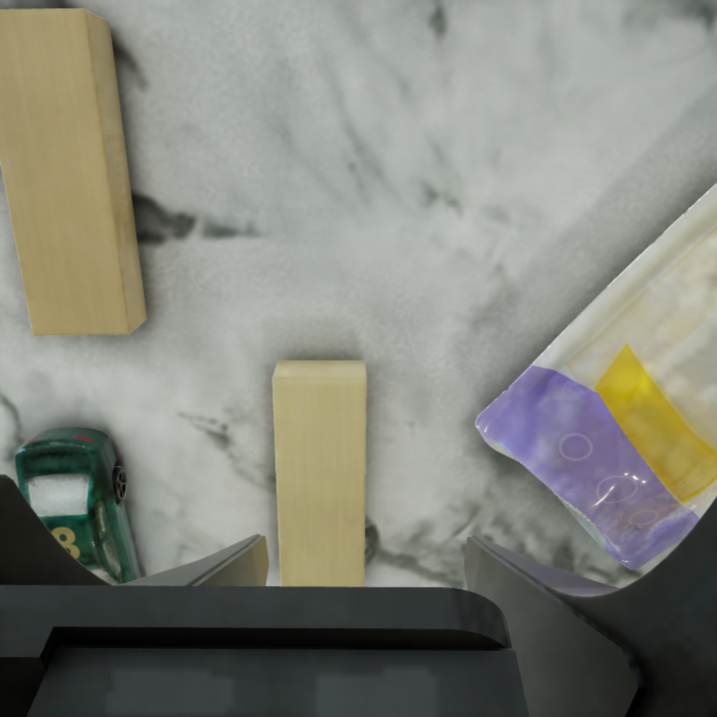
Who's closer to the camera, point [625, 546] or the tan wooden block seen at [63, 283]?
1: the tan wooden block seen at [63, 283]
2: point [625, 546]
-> 1
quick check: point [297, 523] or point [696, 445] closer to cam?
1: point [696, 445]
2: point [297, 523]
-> 1
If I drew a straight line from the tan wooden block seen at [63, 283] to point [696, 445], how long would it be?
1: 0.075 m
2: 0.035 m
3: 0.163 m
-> 3
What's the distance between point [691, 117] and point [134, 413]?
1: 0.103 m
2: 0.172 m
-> 2
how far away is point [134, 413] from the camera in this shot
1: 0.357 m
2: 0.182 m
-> 2
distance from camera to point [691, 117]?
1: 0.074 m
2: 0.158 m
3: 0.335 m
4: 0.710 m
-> 2
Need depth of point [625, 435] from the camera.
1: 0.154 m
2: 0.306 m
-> 1
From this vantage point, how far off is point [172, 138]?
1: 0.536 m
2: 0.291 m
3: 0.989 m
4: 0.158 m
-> 4
